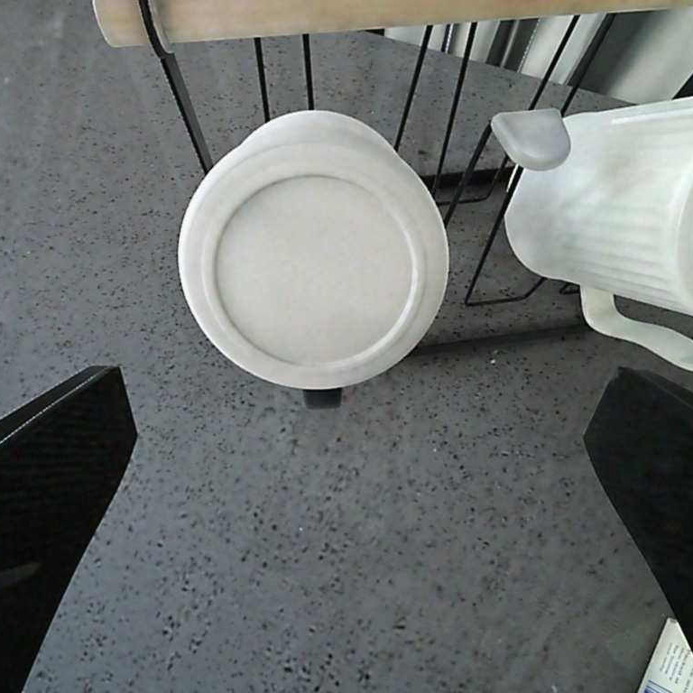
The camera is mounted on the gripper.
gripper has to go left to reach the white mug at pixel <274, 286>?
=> yes
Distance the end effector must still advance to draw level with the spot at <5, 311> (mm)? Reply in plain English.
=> Along the tool axis, the spot at <5, 311> sits beyond the tool tip by 175 millimeters.
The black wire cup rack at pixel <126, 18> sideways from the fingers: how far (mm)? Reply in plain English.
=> Measured sideways from the fingers, the position of the black wire cup rack at pixel <126, 18> is 68 millimeters to the left.
